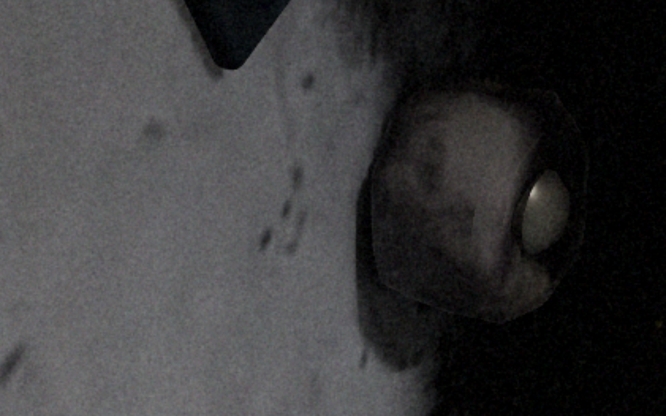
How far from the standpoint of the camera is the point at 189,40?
0.075 m

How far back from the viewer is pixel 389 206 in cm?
9.3

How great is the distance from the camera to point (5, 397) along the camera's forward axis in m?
0.070

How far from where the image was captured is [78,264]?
0.236 feet

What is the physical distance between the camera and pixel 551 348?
133 millimetres

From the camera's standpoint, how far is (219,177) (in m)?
0.081

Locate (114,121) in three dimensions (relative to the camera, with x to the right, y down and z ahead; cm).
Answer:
(-1.2, -0.5, 7.2)

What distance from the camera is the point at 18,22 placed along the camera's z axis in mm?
64

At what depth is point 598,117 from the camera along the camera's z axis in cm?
12.9

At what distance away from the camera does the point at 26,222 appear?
0.068 meters
